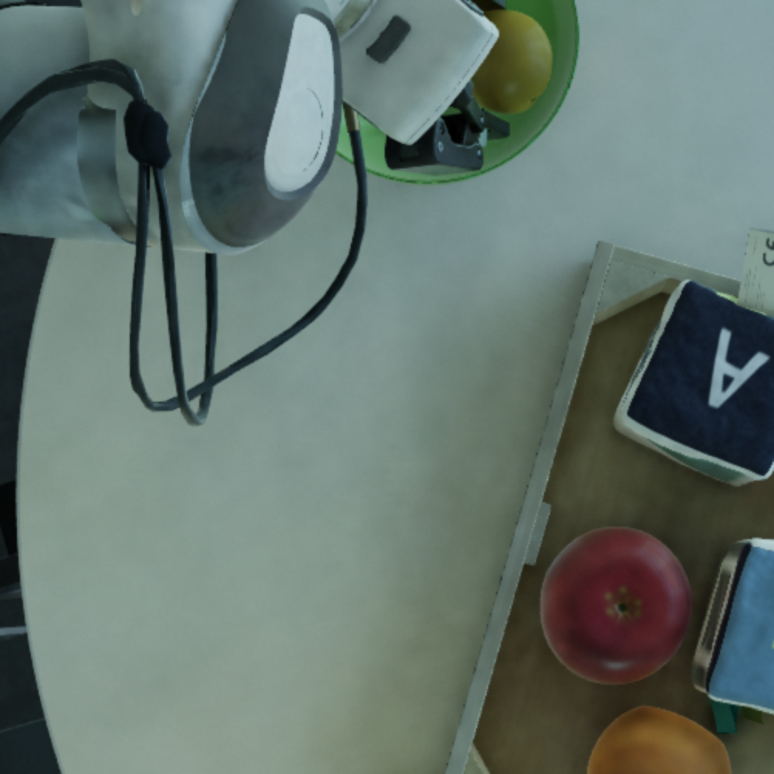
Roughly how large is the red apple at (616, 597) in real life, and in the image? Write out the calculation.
Physical size ≈ 7.6 cm
Endpoints: (616, 526), (616, 684)
Apparent size = 684 − 526 = 158 px
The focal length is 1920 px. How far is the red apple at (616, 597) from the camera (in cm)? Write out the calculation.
Distance from the camera = focal length × physical size / apparent size = 1920 × 7.6 / 158 = 92.4 cm
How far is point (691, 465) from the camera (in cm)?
99.0
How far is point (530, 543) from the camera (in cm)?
96.2
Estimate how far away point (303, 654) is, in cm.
101.1
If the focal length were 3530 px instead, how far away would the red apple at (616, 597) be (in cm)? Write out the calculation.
Distance from the camera = focal length × physical size / apparent size = 3530 × 7.6 / 158 = 169.8 cm
